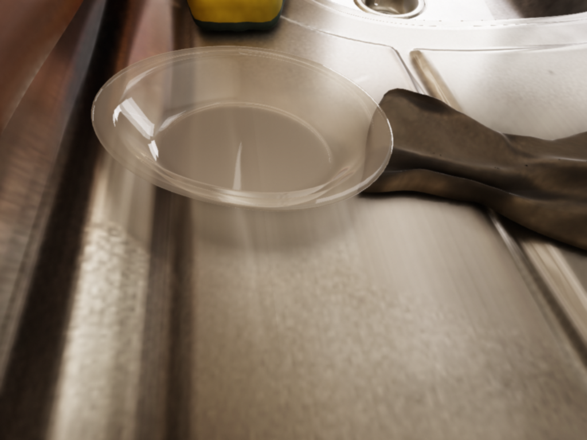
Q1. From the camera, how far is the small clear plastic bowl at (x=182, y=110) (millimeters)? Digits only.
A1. 156

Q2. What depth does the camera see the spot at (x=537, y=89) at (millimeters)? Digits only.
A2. 178

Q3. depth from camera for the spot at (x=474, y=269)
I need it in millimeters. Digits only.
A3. 120

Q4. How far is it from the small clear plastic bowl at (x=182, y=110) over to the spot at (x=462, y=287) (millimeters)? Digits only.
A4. 150

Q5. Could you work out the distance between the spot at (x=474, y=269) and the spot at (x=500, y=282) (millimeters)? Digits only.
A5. 10

